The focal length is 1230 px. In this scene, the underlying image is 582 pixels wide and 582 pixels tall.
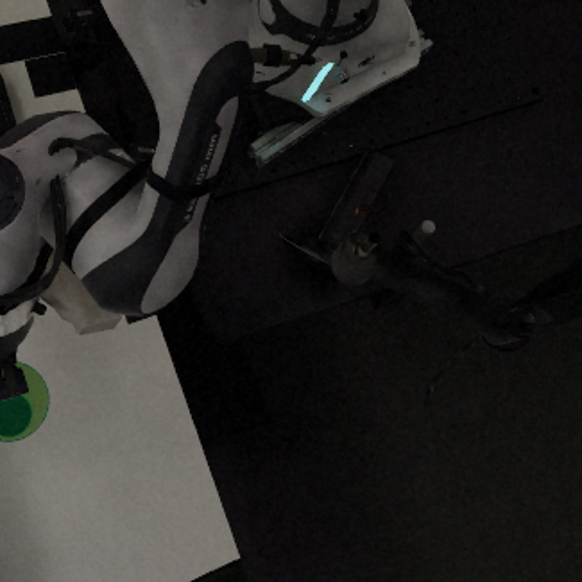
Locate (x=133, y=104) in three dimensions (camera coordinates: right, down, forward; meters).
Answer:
(-0.183, -0.217, 1.418)

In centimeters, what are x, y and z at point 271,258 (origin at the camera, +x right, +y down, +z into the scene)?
(-2.2, -3.7, 139.9)

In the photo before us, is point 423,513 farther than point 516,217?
Yes

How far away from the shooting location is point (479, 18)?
5.068ft

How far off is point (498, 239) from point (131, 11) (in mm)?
757

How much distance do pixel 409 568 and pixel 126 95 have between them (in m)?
1.09

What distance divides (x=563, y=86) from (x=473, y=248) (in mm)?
260

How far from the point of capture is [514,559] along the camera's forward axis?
2.21 m

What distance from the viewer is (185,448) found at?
1.33 metres

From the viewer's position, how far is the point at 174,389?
1348 mm

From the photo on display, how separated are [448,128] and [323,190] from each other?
0.589 feet

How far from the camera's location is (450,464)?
2.24 m

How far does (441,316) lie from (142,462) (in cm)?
110.6

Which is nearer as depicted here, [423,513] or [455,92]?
[455,92]

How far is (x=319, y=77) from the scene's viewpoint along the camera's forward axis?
1.35m

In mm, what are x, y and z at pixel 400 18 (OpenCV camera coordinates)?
(123, -306, 1381)

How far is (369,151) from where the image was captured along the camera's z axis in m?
1.43

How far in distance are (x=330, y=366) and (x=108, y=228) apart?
1.34m

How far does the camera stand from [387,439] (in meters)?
2.22

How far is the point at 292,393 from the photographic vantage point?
2.21 metres
